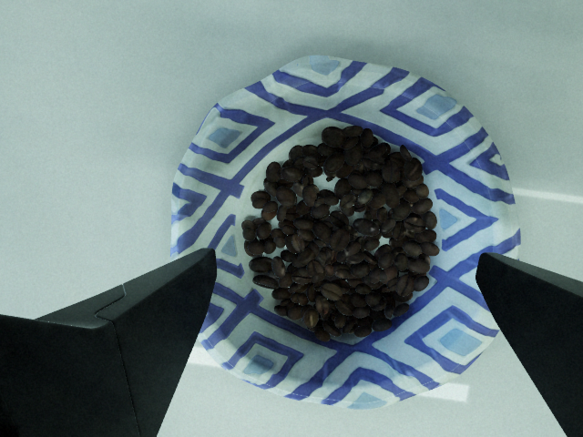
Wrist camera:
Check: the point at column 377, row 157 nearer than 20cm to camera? yes
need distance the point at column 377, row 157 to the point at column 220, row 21 roughly 10cm
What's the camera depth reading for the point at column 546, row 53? roughly 16cm
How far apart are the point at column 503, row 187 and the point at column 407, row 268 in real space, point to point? roughly 6cm
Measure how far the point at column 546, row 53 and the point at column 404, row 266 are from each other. roughly 13cm
